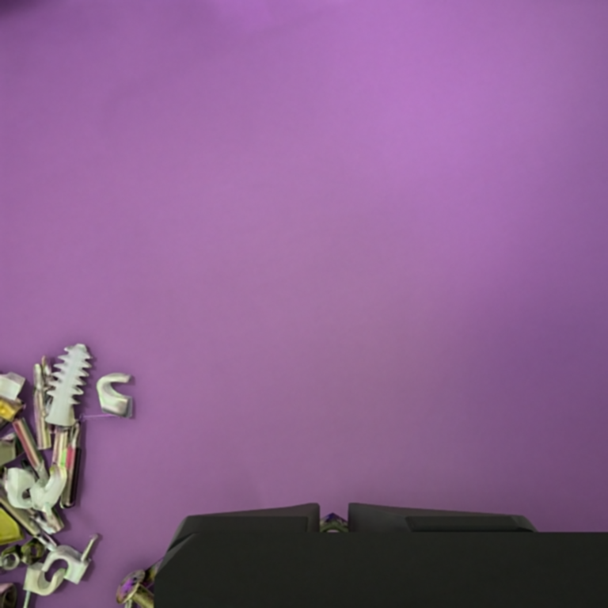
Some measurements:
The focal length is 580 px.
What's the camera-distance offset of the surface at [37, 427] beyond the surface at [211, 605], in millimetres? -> 133 millimeters
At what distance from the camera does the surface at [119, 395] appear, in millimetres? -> 204 millimeters
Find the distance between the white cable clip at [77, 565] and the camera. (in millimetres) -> 205 millimeters
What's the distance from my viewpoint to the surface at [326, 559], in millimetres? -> 76 millimeters
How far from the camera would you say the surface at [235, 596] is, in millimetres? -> 70 millimeters
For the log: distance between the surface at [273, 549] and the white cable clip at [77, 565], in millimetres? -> 160 millimeters
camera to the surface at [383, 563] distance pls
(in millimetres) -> 75 millimeters
